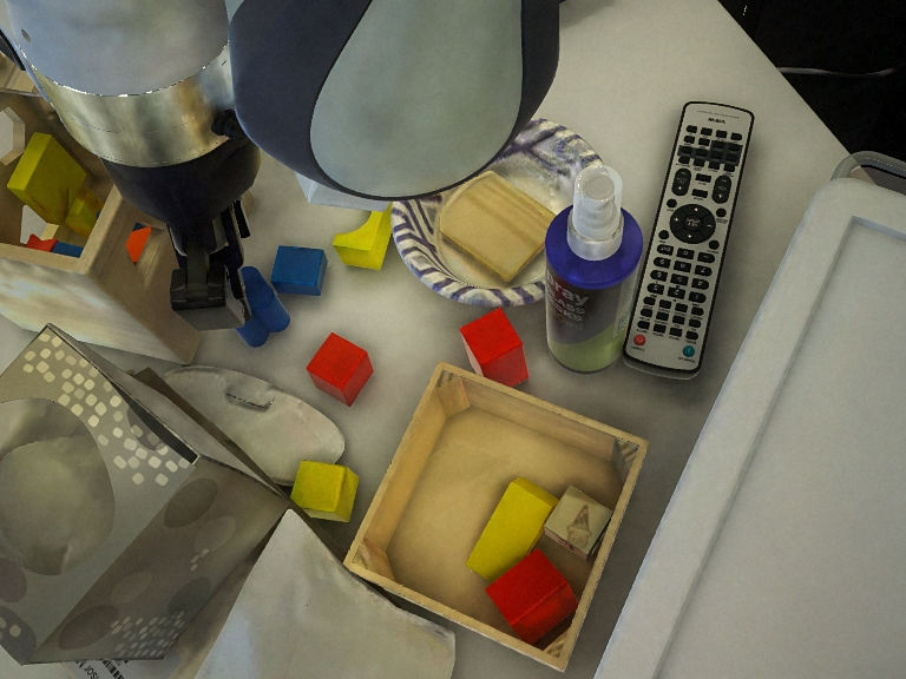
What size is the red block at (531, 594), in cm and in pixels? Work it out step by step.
Actual span ≈ 4.2 cm
Opposite edges: (510, 568), (555, 625)
Span in the image = √((555 - 510)² + (625 - 568)²) = 73 px
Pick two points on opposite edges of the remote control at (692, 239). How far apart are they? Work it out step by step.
Actual span ≈ 4.9 cm
Opposite edges: (652, 230), (726, 248)
Span in the image = √((726 - 652)² + (248 - 230)²) = 76 px
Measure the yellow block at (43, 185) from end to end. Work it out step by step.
Actual span ≈ 4.7 cm
Opposite edges: (32, 209), (63, 148)
Span in the image = √((63 - 32)² + (209 - 148)²) = 68 px
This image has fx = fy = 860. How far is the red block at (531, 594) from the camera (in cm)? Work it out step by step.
Distance from the camera = focal length × actual span / span in the image = 860 × 4.2 / 73 = 49.5 cm
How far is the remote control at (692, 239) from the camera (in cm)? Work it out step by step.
Distance from the camera = focal length × actual span / span in the image = 860 × 4.9 / 76 = 55.4 cm
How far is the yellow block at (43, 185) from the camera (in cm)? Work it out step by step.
Distance from the camera = focal length × actual span / span in the image = 860 × 4.7 / 68 = 59.4 cm
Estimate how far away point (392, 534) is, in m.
0.534
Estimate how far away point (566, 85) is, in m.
0.655
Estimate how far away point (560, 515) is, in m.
0.500
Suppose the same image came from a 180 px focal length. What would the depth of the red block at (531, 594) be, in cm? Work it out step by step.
Distance from the camera = focal length × actual span / span in the image = 180 × 4.2 / 73 = 10.4 cm
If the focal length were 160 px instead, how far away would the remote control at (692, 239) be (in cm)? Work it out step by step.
Distance from the camera = focal length × actual span / span in the image = 160 × 4.9 / 76 = 10.3 cm
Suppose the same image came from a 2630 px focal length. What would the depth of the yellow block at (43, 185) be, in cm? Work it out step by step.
Distance from the camera = focal length × actual span / span in the image = 2630 × 4.7 / 68 = 181.8 cm
